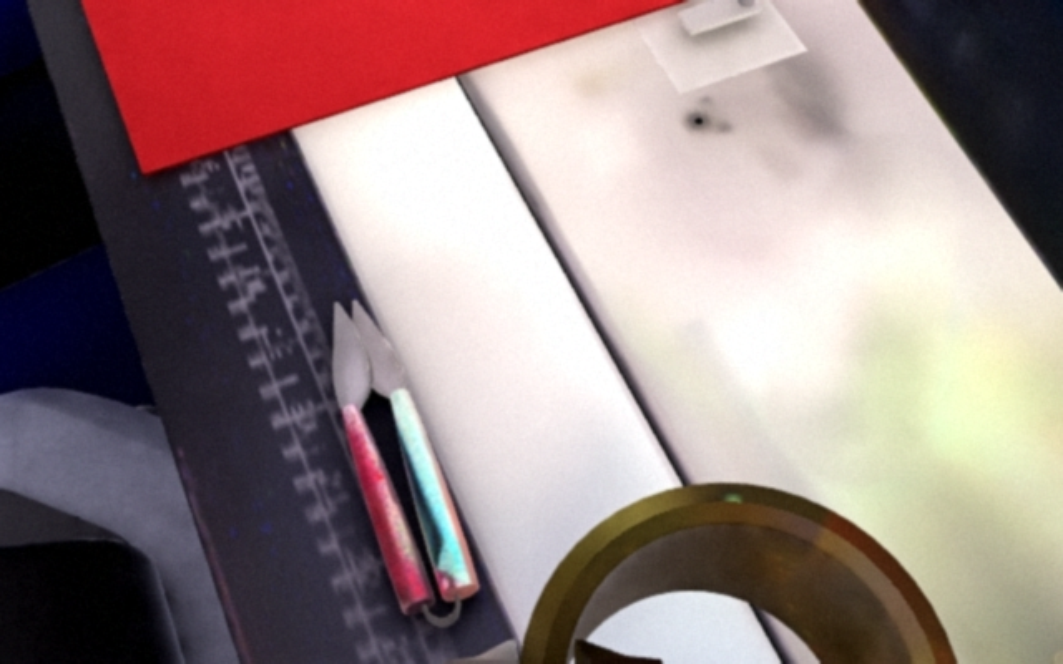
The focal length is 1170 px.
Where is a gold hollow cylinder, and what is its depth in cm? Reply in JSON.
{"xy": [827, 613], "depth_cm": 23.1}
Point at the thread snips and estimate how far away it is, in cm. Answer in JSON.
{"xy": [359, 356], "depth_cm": 34.4}
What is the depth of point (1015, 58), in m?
0.198
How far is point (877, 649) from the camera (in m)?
0.218
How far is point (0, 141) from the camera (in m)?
1.016
